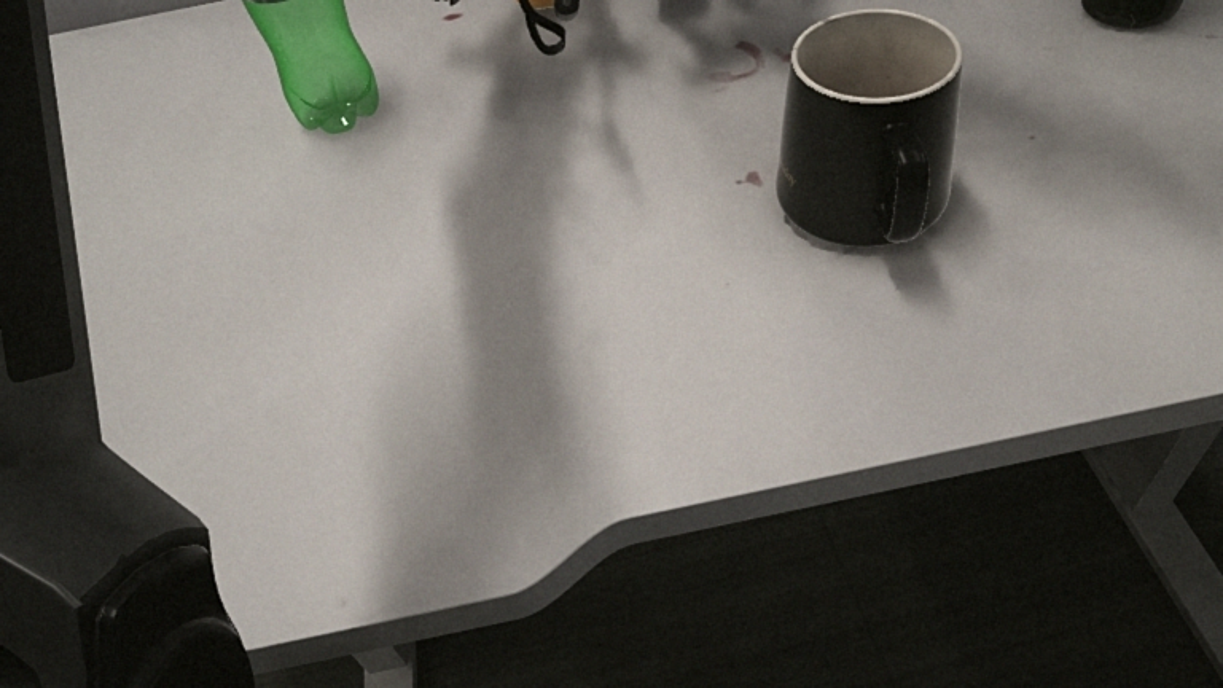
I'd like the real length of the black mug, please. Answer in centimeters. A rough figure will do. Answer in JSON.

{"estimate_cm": 12}

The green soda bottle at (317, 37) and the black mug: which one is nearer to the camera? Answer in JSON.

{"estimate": "black mug"}

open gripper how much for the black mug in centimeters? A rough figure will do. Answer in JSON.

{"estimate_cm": 9}

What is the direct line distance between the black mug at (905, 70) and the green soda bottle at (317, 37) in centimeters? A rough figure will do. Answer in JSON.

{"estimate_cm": 36}

